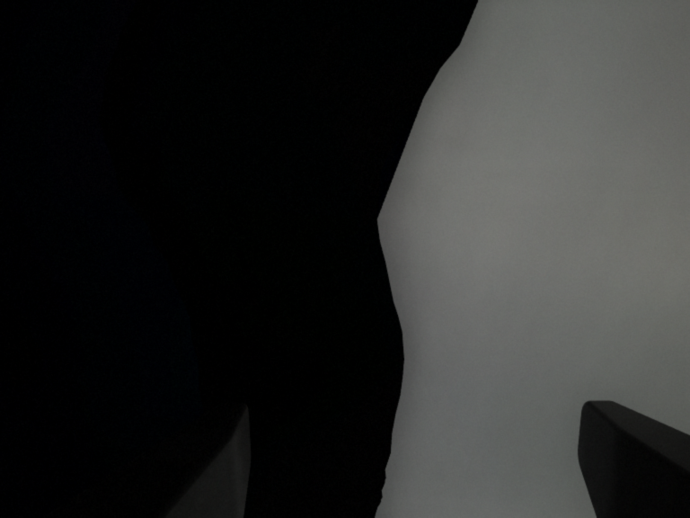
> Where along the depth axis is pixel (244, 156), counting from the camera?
I'd estimate 4.5 inches.
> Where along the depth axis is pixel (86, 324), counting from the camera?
I'd estimate 4.6 inches.
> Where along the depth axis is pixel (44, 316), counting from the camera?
I'd estimate 4.6 inches.
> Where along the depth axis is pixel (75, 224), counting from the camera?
I'd estimate 4.4 inches.
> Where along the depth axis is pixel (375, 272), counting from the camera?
I'd estimate 4.8 inches.
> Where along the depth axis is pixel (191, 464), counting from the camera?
I'd estimate 3.1 inches.
